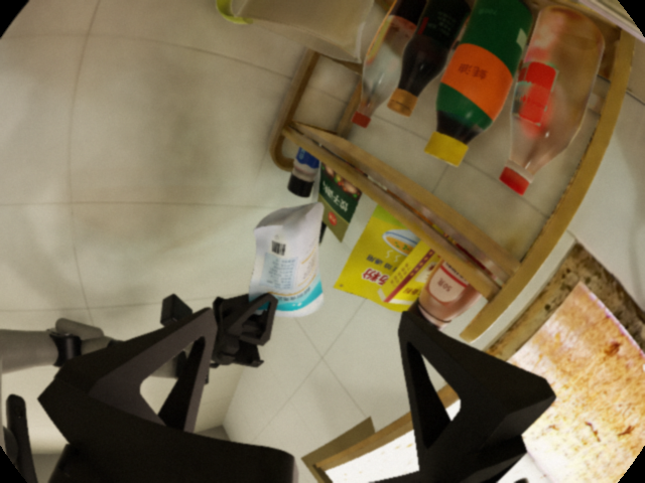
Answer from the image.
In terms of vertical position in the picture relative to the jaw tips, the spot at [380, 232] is further up.
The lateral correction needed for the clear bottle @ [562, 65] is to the right.
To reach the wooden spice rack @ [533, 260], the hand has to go right.
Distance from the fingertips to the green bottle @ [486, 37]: 31 cm.
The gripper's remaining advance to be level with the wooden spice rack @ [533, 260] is 4 cm.
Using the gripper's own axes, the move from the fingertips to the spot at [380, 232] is 8 cm to the right, 4 cm down and 21 cm forward.
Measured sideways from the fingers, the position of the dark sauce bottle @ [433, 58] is 15 cm to the right.
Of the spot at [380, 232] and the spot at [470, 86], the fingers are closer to the spot at [380, 232].
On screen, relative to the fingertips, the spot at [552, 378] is lower.
